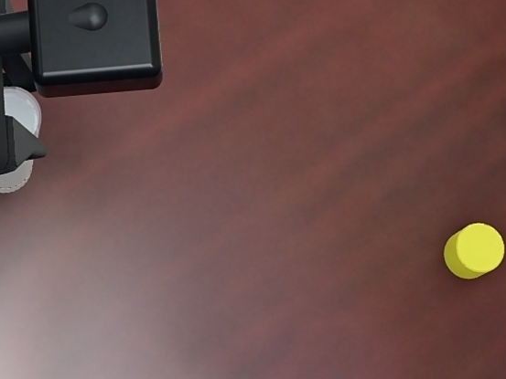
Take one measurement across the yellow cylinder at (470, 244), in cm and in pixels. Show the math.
Physical size: about 2.5 cm
Edge pixels: (463, 229), (484, 272)
Apparent size = sqrt((484 - 463)^2 + (272 - 229)^2) = 48 px
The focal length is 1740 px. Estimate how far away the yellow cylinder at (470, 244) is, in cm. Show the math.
Distance = focal length * physical size / apparent size = 1740 * 2.5 / 48 = 90.6 cm
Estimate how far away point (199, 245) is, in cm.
89.4
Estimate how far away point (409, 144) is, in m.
0.922
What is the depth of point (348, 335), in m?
0.892
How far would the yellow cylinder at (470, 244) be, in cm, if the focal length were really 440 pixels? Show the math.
Distance = focal length * physical size / apparent size = 440 * 2.5 / 48 = 22.9 cm
